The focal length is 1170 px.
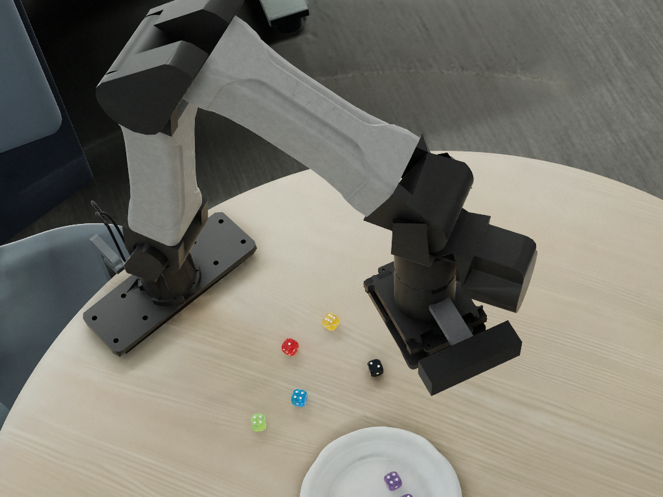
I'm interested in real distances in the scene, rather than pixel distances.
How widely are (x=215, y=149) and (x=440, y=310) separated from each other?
1.379 meters

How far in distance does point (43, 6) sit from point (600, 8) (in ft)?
4.050

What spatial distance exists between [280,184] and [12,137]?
0.431 m

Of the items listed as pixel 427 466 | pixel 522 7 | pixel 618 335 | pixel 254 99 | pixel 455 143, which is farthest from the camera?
pixel 522 7

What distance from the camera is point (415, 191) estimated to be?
3.076ft

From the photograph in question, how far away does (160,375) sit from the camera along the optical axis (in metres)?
1.250

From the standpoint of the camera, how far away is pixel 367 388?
4.003ft

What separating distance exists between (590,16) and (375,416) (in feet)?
5.027

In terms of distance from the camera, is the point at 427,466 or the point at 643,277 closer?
the point at 427,466

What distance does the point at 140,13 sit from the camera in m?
2.608

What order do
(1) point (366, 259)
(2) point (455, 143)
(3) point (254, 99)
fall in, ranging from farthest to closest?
(2) point (455, 143), (1) point (366, 259), (3) point (254, 99)

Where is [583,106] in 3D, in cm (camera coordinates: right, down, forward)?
(50.5, -28.5, 235.0)

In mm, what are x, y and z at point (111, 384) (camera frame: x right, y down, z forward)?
(-234, 145, 1249)

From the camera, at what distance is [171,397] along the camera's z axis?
1.234 meters

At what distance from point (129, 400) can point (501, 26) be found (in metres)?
1.519

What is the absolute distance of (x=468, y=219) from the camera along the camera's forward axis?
3.260ft

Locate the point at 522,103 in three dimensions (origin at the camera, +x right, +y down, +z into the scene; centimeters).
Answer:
(38.5, -29.4, 236.8)

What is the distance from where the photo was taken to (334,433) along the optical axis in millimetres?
1194

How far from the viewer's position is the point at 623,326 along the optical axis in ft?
4.053

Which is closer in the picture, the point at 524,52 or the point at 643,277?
the point at 643,277

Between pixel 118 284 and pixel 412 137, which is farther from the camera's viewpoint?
pixel 118 284

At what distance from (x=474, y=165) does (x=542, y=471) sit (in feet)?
1.271

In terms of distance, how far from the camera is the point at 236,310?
128.7 centimetres
